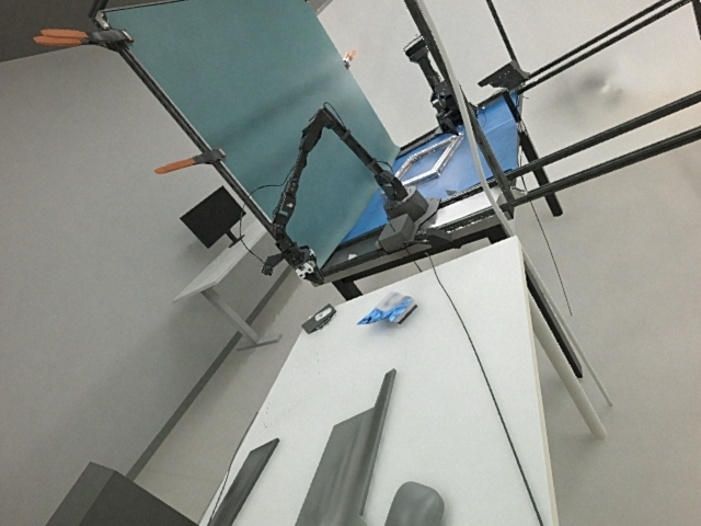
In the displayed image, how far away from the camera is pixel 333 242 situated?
1452mm

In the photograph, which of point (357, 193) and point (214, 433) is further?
point (214, 433)

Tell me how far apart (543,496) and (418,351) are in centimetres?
34.0

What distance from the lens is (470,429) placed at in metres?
0.53

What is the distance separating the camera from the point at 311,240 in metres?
1.39

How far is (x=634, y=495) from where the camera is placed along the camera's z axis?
3.058 feet

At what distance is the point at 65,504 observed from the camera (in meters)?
0.76

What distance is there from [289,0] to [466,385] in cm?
193.2

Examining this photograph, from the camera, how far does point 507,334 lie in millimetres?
628

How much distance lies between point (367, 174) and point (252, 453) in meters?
1.40

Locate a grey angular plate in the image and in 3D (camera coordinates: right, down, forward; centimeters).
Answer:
(348, 441), at (-0.3, 31.2, 63.7)

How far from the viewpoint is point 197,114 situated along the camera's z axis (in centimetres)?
116.3

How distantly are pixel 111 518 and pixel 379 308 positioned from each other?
0.70 meters

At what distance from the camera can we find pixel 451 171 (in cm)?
138.8

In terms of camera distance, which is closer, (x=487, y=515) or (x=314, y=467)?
(x=487, y=515)

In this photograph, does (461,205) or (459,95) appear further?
(461,205)

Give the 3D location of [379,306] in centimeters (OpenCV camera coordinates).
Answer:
(7.1, 10.6, 88.9)

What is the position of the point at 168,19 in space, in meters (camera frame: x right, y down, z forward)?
(-0.593, -0.793, 1.181)
